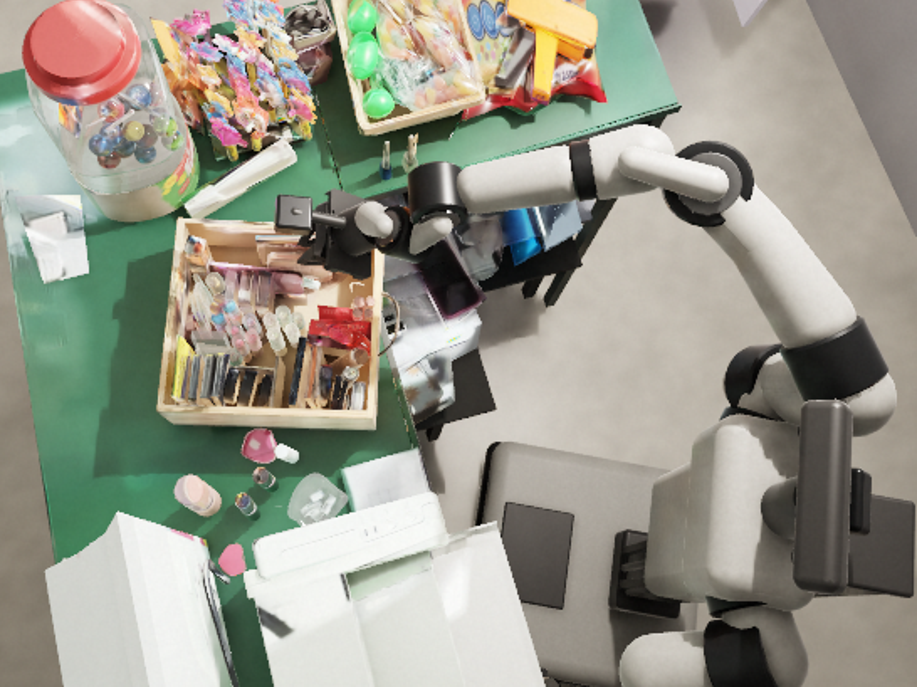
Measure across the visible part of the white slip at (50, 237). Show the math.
Physical size ≈ 7.5 cm
Edge pixels: (30, 240), (83, 233)
Apparent size = √((83 − 30)² + (240 − 233)²) = 53 px
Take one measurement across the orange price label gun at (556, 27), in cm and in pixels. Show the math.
Physical size ≈ 13.8 cm
Edge pixels: (500, 16), (596, 35)
Apparent size = √((596 − 500)² + (35 − 16)²) = 98 px
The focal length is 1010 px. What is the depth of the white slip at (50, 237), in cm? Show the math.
Distance from the camera = focal length × physical size ÷ apparent size = 1010 × 7.5 ÷ 53 = 142.9 cm
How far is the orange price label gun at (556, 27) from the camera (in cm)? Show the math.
Distance from the camera = focal length × physical size ÷ apparent size = 1010 × 13.8 ÷ 98 = 142.2 cm
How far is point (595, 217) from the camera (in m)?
1.96
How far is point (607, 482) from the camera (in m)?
2.20
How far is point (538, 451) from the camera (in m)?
2.23
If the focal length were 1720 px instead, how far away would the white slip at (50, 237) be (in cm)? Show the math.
Distance from the camera = focal length × physical size ÷ apparent size = 1720 × 7.5 ÷ 53 = 243.4 cm
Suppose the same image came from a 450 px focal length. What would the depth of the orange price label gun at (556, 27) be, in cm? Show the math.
Distance from the camera = focal length × physical size ÷ apparent size = 450 × 13.8 ÷ 98 = 63.4 cm
